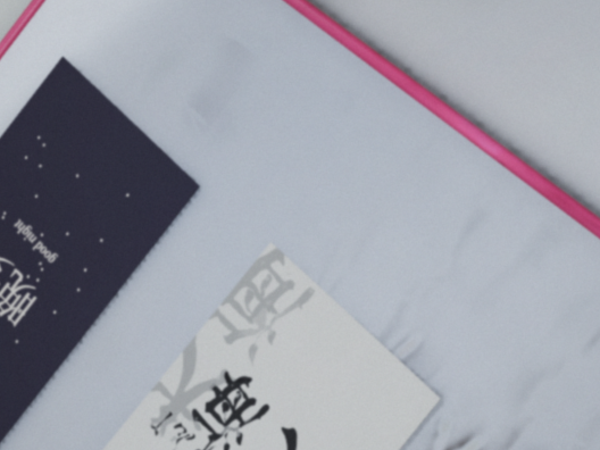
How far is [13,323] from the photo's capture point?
691 mm

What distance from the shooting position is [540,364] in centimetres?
58.4

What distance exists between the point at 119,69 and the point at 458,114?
148 mm

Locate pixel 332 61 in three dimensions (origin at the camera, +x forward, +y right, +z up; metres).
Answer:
(0.659, 0.012, 0.058)

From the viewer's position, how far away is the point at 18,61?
28.85 inches

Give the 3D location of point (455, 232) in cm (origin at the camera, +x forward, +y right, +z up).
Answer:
(61.4, 5.2, -0.2)

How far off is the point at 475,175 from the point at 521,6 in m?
0.065

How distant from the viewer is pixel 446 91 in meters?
0.641

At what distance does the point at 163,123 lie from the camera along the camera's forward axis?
0.688m

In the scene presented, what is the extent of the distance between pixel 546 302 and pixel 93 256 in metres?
0.181

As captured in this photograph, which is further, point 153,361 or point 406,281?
point 153,361

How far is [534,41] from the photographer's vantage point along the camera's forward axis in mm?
630

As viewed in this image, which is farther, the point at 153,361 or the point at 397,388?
the point at 153,361

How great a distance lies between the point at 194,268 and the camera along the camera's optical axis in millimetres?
660

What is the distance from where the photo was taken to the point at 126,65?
0.705 metres

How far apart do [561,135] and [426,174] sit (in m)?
0.047
